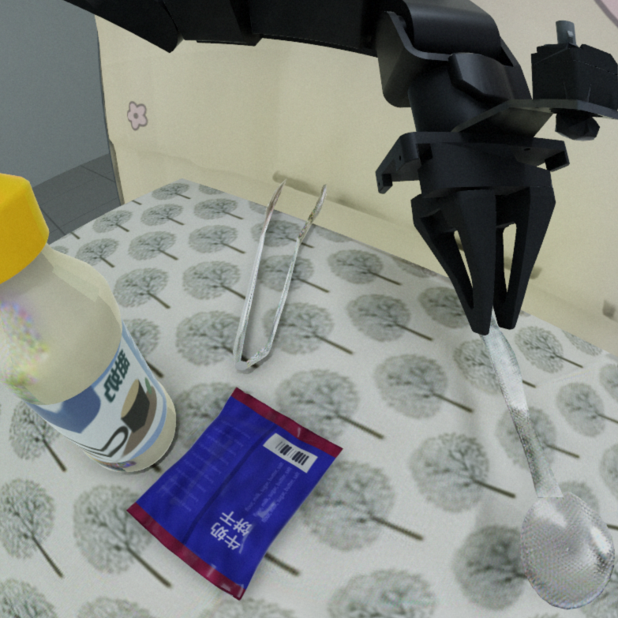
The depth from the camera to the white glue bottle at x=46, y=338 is 0.083m.
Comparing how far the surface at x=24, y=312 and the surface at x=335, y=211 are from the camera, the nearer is the surface at x=24, y=312.
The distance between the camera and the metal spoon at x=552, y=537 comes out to 0.088m.
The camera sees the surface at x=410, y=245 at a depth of 0.383m.
